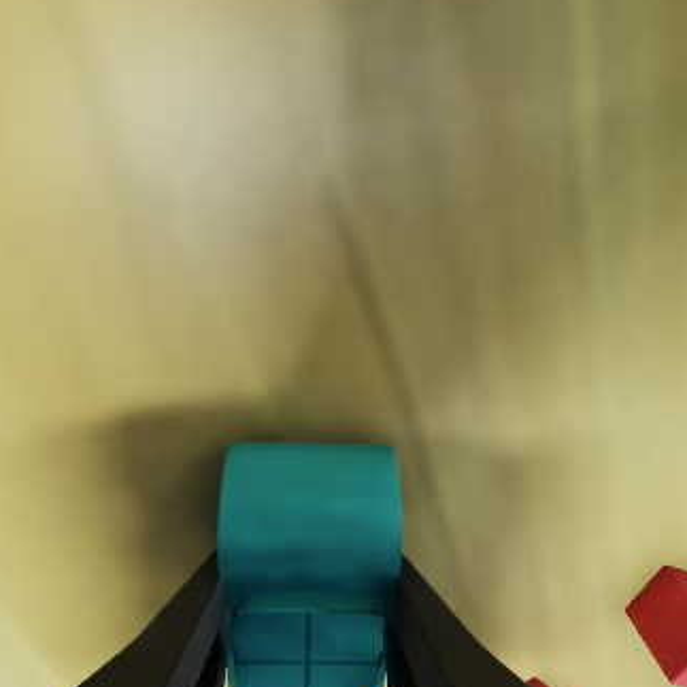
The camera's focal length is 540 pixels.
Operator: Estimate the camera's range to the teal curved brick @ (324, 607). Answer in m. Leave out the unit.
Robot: 0.087
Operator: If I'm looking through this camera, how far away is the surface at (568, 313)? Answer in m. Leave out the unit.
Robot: 0.096
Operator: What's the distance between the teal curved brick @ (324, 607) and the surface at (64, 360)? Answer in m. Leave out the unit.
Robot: 0.063
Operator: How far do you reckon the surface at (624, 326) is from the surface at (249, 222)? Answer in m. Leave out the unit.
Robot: 0.066
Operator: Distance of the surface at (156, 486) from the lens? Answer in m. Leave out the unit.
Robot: 0.105
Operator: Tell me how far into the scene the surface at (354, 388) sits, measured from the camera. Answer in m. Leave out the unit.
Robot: 0.099
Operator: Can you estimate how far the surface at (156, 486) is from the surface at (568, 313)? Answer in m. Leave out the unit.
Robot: 0.084
